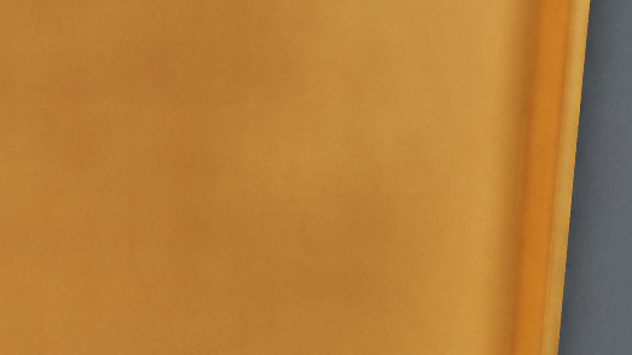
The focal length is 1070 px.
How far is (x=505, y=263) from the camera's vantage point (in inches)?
8.30

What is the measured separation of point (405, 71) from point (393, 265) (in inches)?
1.54

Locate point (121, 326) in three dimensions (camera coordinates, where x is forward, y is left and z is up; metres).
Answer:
(0.218, 0.039, -0.030)

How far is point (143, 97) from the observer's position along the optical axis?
0.202 m

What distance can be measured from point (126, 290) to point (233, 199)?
0.030 m

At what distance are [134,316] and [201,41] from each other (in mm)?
59

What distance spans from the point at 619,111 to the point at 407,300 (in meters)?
0.055

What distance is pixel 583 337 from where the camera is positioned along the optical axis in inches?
8.67

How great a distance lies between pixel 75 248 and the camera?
0.699 ft

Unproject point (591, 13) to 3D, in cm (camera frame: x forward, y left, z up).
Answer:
(19.8, -5.1, 3.0)

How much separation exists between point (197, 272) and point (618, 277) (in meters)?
0.084

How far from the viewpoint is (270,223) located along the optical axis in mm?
210

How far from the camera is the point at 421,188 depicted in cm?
20.7

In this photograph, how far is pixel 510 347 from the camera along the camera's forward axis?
21.5cm

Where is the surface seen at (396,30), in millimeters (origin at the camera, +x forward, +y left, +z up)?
(197, -15, 27)

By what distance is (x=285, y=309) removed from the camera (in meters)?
0.216

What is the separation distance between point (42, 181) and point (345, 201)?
0.059 m

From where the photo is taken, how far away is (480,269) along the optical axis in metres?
0.212
